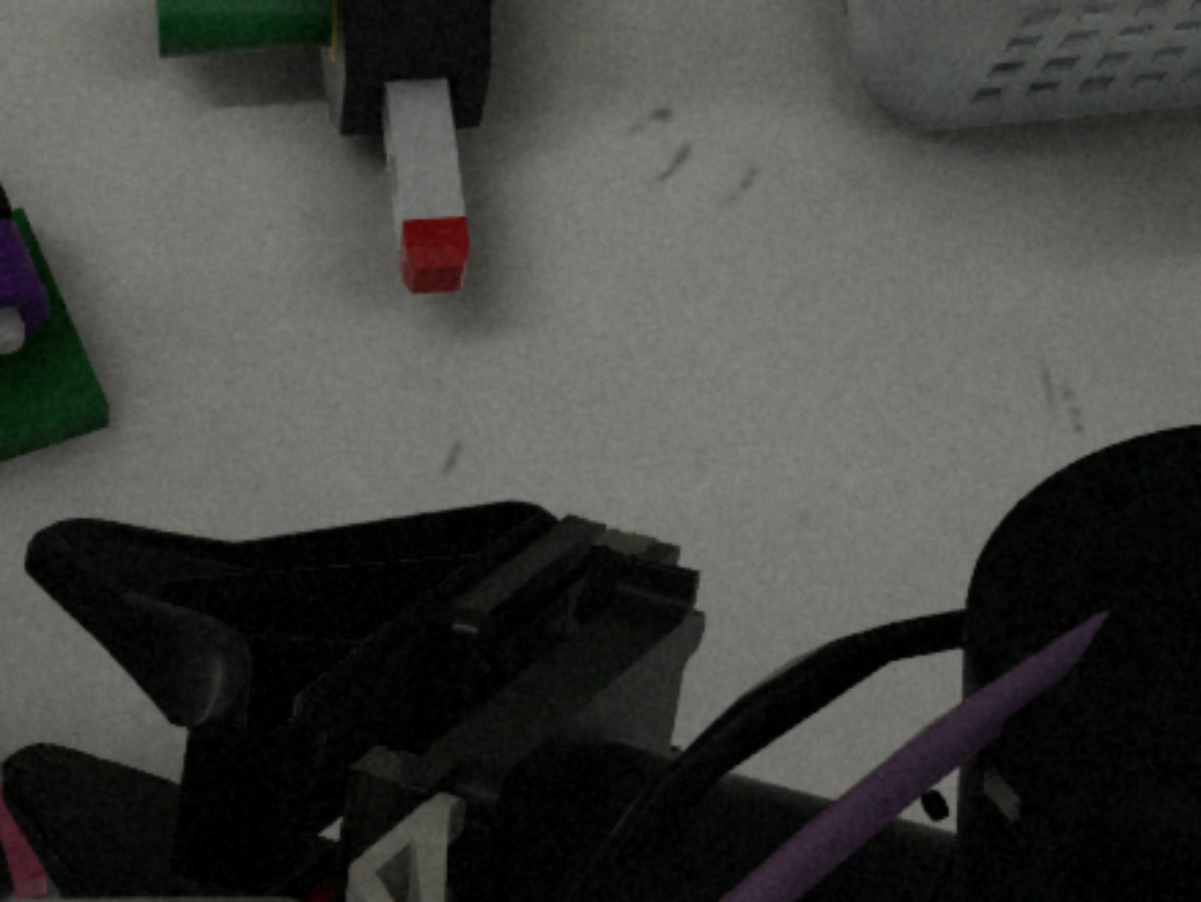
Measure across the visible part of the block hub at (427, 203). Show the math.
Actual span ≈ 4.3 cm
Opposite edges: (412, 80), (439, 293)
Span in pixels = √((439 - 412)² + (293 - 80)²) = 215 px
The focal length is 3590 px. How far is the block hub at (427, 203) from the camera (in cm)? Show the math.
Depth = focal length × actual span / span in pixels = 3590 × 4.3 / 215 = 71.8 cm
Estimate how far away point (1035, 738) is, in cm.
35.4
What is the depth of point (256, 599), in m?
0.494
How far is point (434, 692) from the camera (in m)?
0.456
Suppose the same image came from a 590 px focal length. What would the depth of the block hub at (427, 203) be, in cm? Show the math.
Depth = focal length × actual span / span in pixels = 590 × 4.3 / 215 = 11.8 cm
